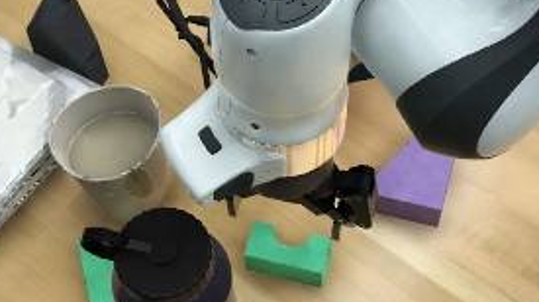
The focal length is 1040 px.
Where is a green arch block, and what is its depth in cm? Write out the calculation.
Location: (265, 244)
Endpoints: (247, 243), (328, 263)
Span in the image = sqrt((328 - 247)^2 + (263 - 243)^2) = 83 px
Physical span: about 7.7 cm
Distance = focal length * physical span / span in the image = 1040 * 7.7 / 83 = 96.5 cm
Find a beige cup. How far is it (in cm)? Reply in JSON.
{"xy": [124, 175], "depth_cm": 91.7}
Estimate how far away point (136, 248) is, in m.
0.788
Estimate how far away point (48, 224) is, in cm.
102.8
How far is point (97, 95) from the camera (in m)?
0.955
